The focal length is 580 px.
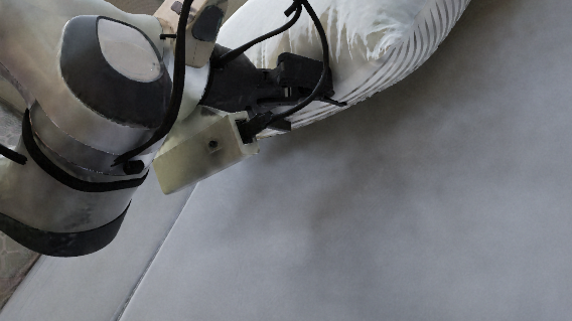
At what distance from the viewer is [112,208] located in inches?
17.21

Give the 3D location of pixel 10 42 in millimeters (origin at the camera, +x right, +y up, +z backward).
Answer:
(-194, 83, -405)

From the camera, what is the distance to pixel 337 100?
60.5cm

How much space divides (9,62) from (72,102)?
7.1cm

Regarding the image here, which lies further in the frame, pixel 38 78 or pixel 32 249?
pixel 32 249

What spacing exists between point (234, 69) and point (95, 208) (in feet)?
0.617

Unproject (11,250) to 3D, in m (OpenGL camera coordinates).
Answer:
(-0.660, -0.216, -1.387)

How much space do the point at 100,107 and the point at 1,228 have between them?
0.139 meters

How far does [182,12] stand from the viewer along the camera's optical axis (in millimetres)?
358

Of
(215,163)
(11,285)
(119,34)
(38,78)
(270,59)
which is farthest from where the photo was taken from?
(11,285)

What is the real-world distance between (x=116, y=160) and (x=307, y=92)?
240 mm

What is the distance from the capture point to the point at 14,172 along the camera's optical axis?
0.423 m

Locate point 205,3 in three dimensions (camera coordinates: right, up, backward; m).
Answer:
(-0.067, 0.132, -0.486)

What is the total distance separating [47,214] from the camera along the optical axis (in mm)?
420

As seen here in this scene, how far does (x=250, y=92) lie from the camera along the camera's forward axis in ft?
1.801

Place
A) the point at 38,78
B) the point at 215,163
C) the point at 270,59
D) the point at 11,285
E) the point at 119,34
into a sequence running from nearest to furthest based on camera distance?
the point at 38,78 → the point at 119,34 → the point at 215,163 → the point at 270,59 → the point at 11,285

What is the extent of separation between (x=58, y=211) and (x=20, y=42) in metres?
0.123

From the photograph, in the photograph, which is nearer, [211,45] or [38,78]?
[38,78]

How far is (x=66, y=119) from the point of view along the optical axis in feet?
1.249

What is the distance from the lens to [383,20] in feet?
1.646

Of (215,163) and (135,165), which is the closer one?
(135,165)

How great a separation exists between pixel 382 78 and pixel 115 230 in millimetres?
281

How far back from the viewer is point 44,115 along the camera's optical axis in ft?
1.278
